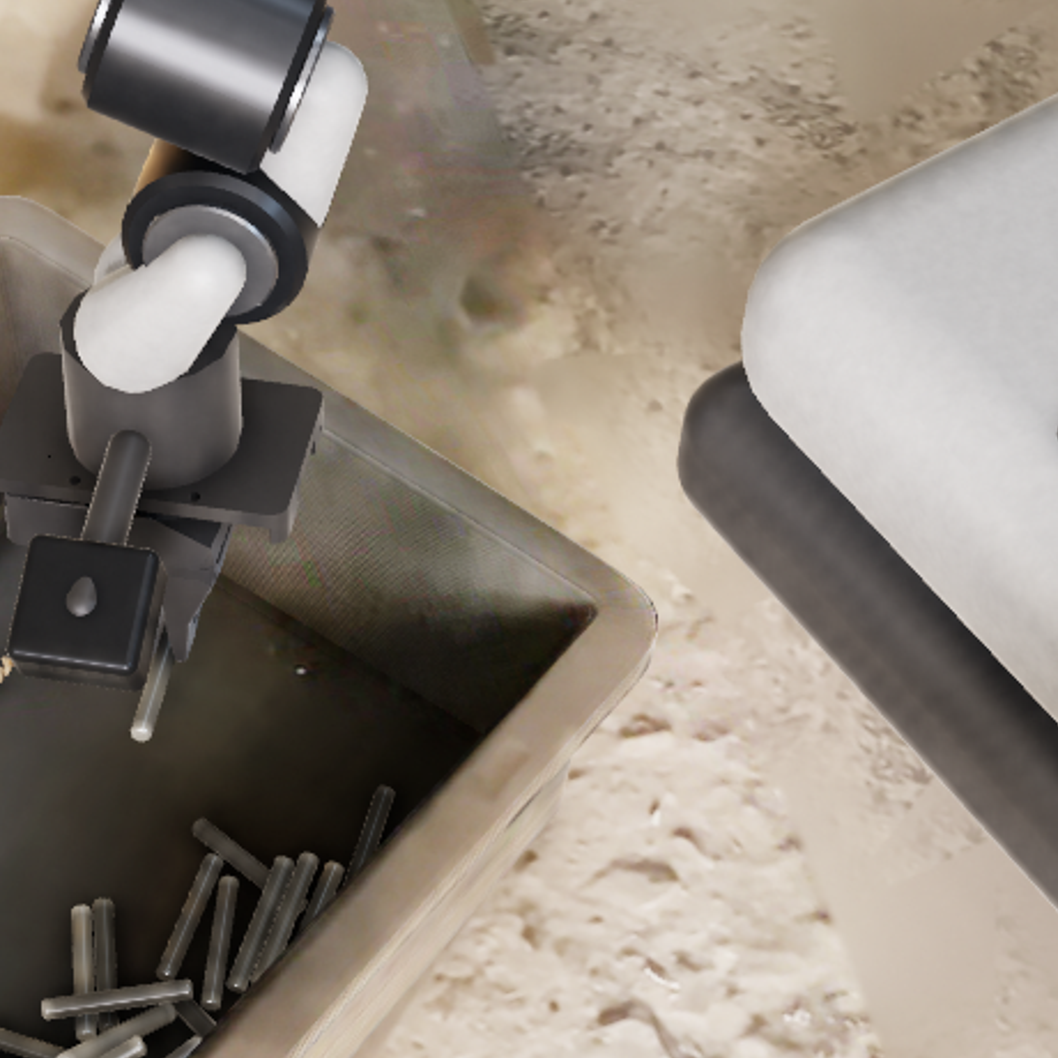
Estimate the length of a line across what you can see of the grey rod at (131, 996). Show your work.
Real size ~ 5.4 cm
Endpoints: (41, 1010), (192, 988)
Size in the image = sqrt((192 - 41)**2 + (1010 - 988)**2) = 153 px
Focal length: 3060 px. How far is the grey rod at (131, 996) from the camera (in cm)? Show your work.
Depth = focal length * real size / size in the image = 3060 * 5.4 / 153 = 108.0 cm
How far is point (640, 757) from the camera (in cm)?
118.8
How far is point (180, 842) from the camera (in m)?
1.149
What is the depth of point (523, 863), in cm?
115.8
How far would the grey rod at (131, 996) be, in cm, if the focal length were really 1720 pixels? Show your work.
Depth = focal length * real size / size in the image = 1720 * 5.4 / 153 = 60.7 cm
